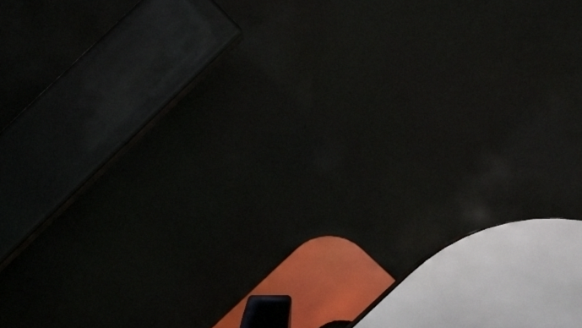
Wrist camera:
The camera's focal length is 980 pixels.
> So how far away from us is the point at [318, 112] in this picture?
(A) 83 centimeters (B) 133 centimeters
A
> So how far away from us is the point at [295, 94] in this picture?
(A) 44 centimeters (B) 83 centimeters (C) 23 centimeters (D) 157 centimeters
B
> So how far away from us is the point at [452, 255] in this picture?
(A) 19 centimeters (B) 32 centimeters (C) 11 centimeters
A
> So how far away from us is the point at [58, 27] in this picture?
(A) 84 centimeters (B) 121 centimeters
A
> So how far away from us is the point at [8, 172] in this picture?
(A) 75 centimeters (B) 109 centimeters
A
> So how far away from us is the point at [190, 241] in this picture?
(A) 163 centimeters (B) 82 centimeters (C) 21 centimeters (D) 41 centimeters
B
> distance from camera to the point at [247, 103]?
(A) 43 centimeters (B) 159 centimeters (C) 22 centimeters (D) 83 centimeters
D
